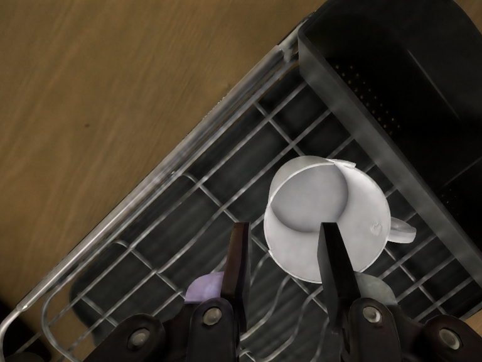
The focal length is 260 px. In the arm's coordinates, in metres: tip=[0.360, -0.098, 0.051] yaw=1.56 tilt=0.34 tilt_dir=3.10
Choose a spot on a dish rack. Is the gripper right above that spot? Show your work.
Dish rack: at (223, 110)
Going straight down, the gripper lands at: (276, 188)
Error right in the picture ≈ -0.033 m
Error up in the picture ≈ 0.058 m
Picture right, in the arm's axes = (cos(yaw), sin(yaw)) = (cos(1.56), sin(1.56)) = (0.011, 1.000)
Picture up, in the arm's axes = (-sin(yaw), cos(yaw)) = (-1.000, 0.011)
Move = error right · picture right + error up · picture up = -0.033 · (0.011, 1.000) + 0.058 · (-1.000, 0.011) = (-0.058, -0.032) m
New position = tip + move = (0.360, -0.098) + (-0.058, -0.032) = (0.302, -0.130) m
Length of the move = √((-0.058)² + (-0.032)²) = 0.066 m
Lined up (within 0.02 m)? 0.066 ≥ 0.02, so no
